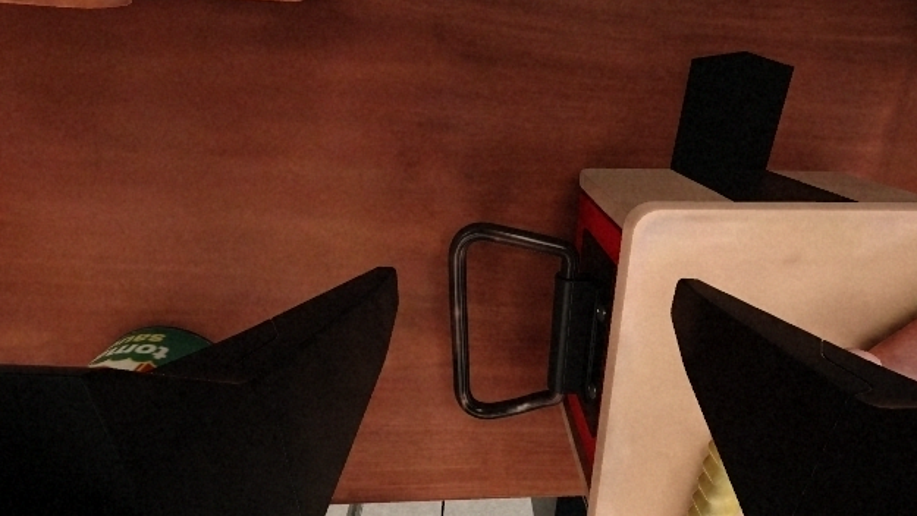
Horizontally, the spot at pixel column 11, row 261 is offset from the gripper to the left.
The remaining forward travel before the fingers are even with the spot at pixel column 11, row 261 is 0.099 m.
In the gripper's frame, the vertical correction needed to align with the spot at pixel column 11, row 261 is 0.042 m down.
